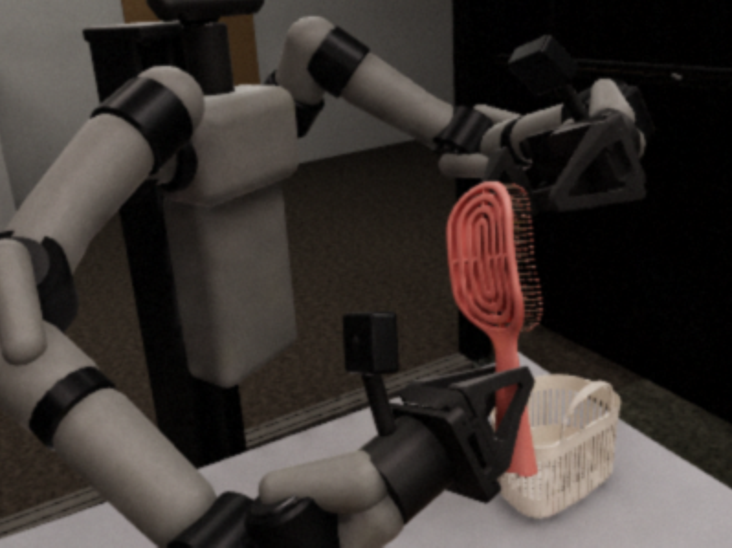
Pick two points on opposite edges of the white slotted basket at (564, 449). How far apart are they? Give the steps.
Actual span ≈ 16.7 cm
Opposite edges: (539, 518), (589, 381)
Span in pixels = √((589 - 539)² + (518 - 381)²) = 146 px
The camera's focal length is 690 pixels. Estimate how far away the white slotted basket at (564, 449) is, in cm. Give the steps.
Distance = focal length × actual span / span in pixels = 690 × 16.7 / 146 = 78.9 cm
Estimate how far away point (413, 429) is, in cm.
46.7
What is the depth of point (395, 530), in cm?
44.7
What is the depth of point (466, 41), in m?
2.013
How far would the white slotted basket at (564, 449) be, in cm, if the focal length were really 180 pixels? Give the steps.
Distance = focal length × actual span / span in pixels = 180 × 16.7 / 146 = 20.6 cm
